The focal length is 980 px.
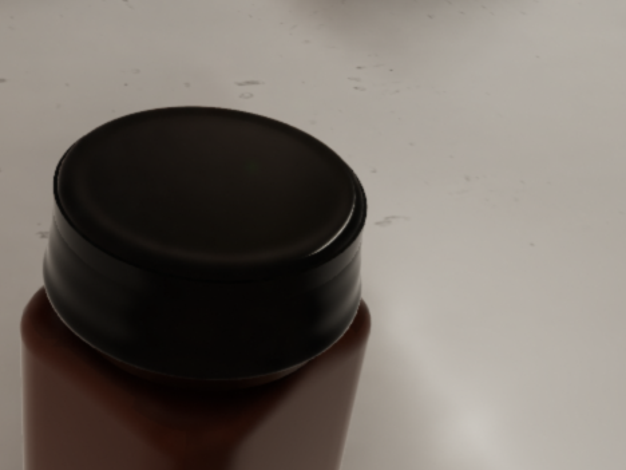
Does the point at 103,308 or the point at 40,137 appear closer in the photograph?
the point at 103,308

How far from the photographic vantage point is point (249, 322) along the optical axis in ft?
0.396

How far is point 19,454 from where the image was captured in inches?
8.59

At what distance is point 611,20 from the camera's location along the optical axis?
0.490 meters

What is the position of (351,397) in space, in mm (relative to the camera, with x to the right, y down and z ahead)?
(6, 26, 155)

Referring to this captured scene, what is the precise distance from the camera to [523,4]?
49.2cm

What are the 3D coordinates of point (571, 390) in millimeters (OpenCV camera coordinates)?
(69, 41, 264)

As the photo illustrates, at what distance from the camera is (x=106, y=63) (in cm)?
37.9

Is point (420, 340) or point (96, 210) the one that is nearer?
point (96, 210)

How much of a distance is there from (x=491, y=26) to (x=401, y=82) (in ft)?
0.280

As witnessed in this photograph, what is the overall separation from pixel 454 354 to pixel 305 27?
210mm

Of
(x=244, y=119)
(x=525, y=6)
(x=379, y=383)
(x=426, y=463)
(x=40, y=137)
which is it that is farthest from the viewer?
(x=525, y=6)

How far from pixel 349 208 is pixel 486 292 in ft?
0.559

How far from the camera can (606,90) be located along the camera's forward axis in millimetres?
422

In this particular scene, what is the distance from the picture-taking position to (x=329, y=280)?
126mm

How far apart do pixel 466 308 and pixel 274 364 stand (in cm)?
16.8

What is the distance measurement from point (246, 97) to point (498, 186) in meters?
0.101

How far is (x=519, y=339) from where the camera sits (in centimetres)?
27.8

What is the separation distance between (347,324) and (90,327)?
0.035 m

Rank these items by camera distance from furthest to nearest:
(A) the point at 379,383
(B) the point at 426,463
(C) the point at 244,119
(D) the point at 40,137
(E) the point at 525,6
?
(E) the point at 525,6, (D) the point at 40,137, (A) the point at 379,383, (B) the point at 426,463, (C) the point at 244,119

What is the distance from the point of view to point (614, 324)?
290 millimetres

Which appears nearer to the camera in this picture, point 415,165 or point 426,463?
point 426,463

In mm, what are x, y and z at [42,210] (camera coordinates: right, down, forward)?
(-83, -7, 295)
